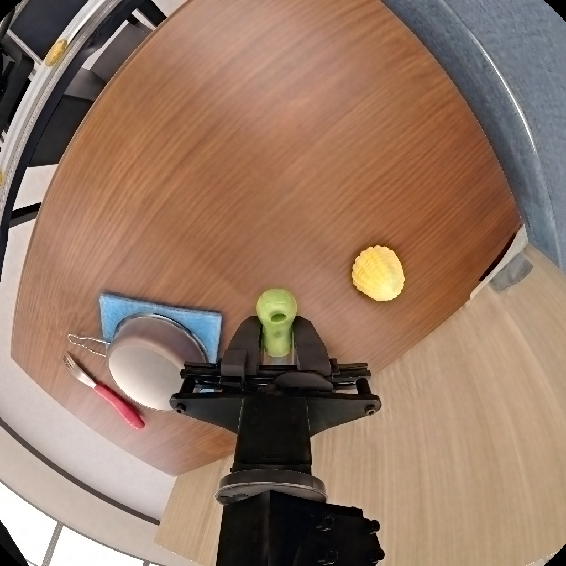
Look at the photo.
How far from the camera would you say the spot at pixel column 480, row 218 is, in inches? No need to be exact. 7 inches
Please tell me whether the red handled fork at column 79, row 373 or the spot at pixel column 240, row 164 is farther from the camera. the red handled fork at column 79, row 373
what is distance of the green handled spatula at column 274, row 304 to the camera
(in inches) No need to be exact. 6 inches
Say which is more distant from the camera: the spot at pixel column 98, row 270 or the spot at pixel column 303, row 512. the spot at pixel column 98, row 270
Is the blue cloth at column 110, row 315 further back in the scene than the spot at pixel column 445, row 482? yes
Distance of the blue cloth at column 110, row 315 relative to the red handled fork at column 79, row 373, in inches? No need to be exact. 5 inches
